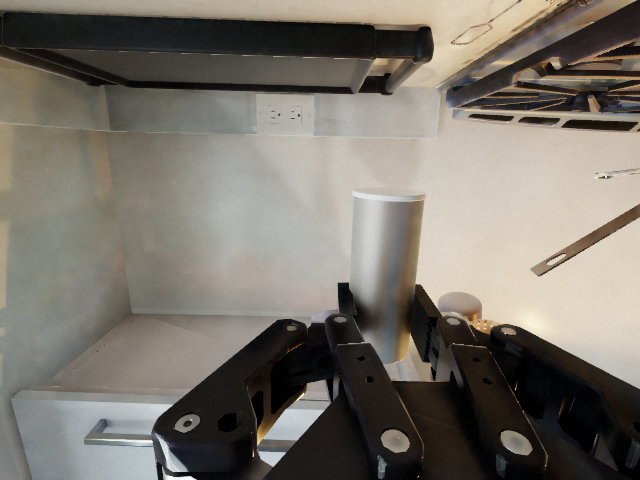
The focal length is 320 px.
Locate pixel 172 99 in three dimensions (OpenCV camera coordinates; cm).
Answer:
(-29.1, -27.9, 64.0)

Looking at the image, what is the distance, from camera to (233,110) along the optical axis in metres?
0.642

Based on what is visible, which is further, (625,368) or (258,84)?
(625,368)

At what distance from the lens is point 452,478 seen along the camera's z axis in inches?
2.47

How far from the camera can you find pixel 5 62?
1.463ft

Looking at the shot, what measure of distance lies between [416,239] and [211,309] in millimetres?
745

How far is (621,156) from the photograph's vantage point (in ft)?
2.202

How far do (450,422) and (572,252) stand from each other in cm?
27.3

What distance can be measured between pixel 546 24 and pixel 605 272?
700mm

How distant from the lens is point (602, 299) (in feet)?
2.492

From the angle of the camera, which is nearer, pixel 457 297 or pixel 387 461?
pixel 387 461

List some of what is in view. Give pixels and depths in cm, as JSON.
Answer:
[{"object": "metal ladle", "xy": [588, 242], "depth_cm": 26.8}, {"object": "metal canister", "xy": [392, 277], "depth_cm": 13.8}, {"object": "black tray", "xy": [291, 63], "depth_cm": 39.8}]

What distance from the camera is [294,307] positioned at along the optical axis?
78.6 cm

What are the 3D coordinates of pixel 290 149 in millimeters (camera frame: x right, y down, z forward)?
(-63, -195, 688)

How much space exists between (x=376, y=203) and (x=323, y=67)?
34.9cm

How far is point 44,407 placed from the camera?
0.488 metres

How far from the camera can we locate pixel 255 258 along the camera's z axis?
0.755 meters

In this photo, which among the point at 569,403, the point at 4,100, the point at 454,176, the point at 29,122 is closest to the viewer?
the point at 569,403
